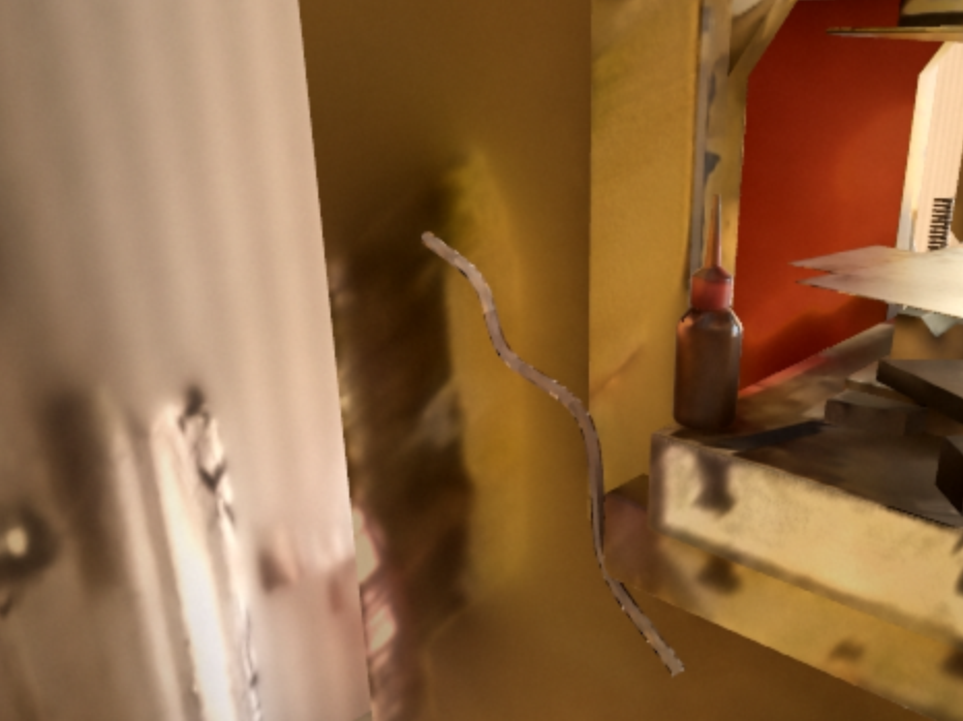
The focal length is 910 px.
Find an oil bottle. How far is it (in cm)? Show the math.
Position in the image: (697, 346)
Opposite edges: (703, 429), (710, 310)
Apparent size = sqrt((710 - 703)^2 + (429 - 310)^2) = 119 px
Actual size: about 7.3 cm
Distance from the camera = focal length * actual size / apparent size = 910 * 7.3 / 119 = 55.8 cm
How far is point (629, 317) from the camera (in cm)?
59.9
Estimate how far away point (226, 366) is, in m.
1.276
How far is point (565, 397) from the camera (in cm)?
60.7
